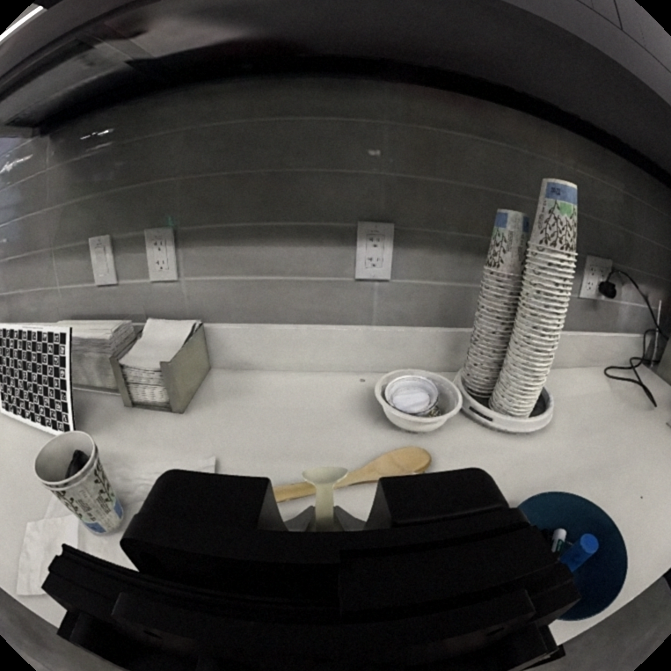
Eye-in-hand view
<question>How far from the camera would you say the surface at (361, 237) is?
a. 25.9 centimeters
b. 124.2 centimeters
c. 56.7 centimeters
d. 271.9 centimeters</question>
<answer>c</answer>
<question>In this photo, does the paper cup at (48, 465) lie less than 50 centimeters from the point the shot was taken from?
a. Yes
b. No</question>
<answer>a</answer>
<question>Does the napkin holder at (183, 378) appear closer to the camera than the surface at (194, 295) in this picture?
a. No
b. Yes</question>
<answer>b</answer>
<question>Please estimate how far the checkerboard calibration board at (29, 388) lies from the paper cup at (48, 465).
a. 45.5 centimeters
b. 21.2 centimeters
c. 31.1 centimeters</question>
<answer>c</answer>
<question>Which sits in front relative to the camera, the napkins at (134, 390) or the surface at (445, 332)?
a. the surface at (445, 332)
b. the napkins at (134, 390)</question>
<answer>b</answer>
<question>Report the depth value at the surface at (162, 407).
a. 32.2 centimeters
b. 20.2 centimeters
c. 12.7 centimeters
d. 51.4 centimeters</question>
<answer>d</answer>
